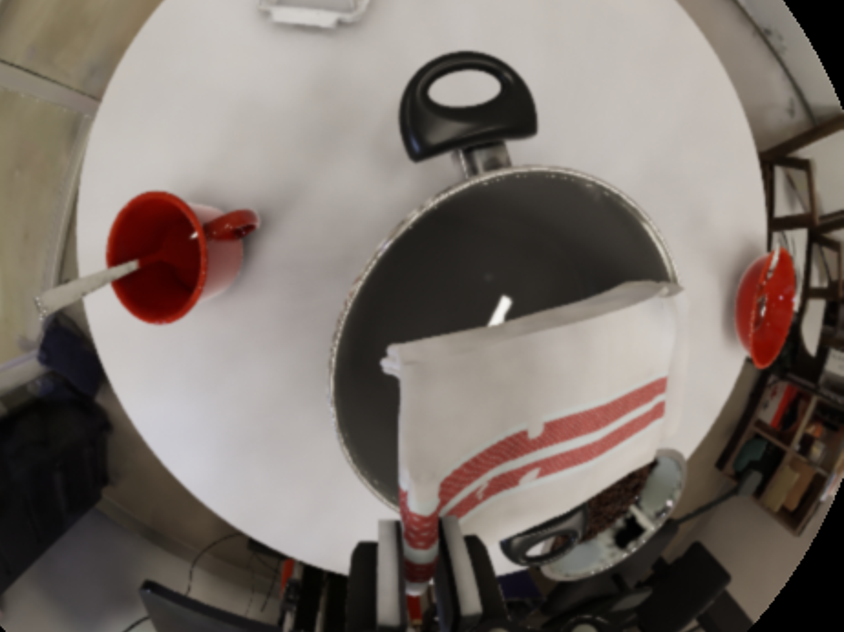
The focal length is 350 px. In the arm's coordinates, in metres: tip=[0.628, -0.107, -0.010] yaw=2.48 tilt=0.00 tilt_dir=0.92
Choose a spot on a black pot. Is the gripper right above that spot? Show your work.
Black pot: pixel (457, 130)
Going straight down, the gripper lands at: (399, 409)
Error right in the image ≈ 0.030 m
Error up in the image ≈ 0.142 m
Image right, in the arm's axes = (cos(yaw), sin(yaw)) = (cos(2.48), sin(2.48)) = (-0.789, 0.614)
Image up, in the arm's axes = (-sin(yaw), cos(yaw)) = (-0.614, -0.789)
Move = error right × image right + error up × image up = 0.030 × (-0.789, 0.614) + 0.142 × (-0.614, -0.789) = (-0.111, -0.094) m
Target = tip + move = (0.628, -0.107) + (-0.111, -0.094) = (0.517, -0.201) m
Distance to move = √((-0.111)² + (-0.094)²) = 0.145 m
Lined up (within 0.02 m)? 0.145 ≥ 0.02, so no
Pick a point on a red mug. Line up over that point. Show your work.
Red mug: pixel (156, 210)
Going straight down, the gripper lands at: (399, 409)
Error right in the image ≈ -0.179 m
Error up in the image ≈ 0.113 m
Image right, in the arm's axes = (cos(yaw), sin(yaw)) = (cos(2.48), sin(2.48)) = (-0.789, 0.614)
Image up, in the arm's axes = (-sin(yaw), cos(yaw)) = (-0.614, -0.789)
Move = error right × image right + error up × image up = -0.179 × (-0.789, 0.614) + 0.113 × (-0.614, -0.789) = (0.072, -0.199) m
Target = tip + move = (0.628, -0.107) + (0.072, -0.199) = (0.700, -0.306) m
Distance to move = √(0.072² + (-0.199)²) = 0.212 m
Lined up before the move (within 0.02 m)? 0.212 ≥ 0.02, so no
